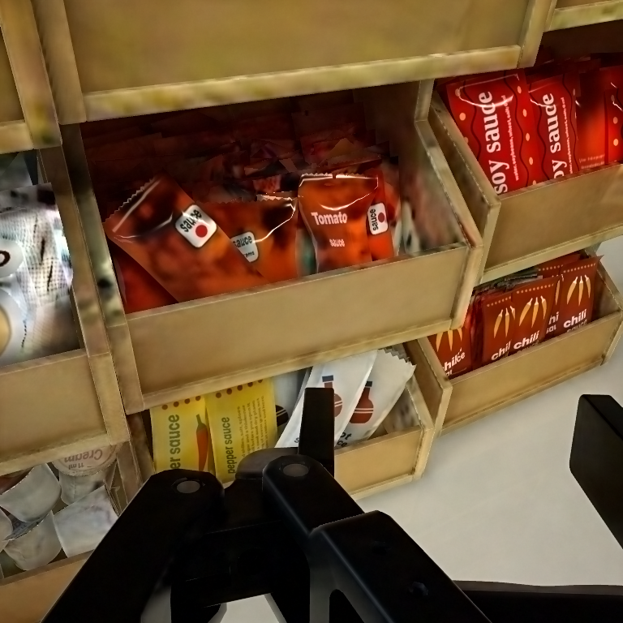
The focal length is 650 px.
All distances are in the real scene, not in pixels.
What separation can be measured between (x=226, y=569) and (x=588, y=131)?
331mm

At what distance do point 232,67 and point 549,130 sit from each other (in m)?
0.21

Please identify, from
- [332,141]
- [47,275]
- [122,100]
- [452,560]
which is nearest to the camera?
[122,100]

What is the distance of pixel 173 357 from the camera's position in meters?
0.26

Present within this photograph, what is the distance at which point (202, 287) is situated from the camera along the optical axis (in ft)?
0.89

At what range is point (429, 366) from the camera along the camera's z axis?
1.316 feet

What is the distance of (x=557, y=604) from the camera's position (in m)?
0.09

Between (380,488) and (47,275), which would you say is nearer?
(47,275)

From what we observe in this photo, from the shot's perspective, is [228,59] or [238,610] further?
[238,610]

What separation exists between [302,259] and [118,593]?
9.38 inches

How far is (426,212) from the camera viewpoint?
31.4cm

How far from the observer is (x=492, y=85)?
32.8 cm

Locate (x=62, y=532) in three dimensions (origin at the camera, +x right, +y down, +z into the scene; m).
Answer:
(-0.117, 0.104, 0.309)

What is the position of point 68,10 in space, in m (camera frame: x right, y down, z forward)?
(-0.063, -0.078, 0.170)

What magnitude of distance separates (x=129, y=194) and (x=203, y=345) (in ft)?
0.27

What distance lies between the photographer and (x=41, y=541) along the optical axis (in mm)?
334

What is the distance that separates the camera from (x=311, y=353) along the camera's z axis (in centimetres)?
29.3
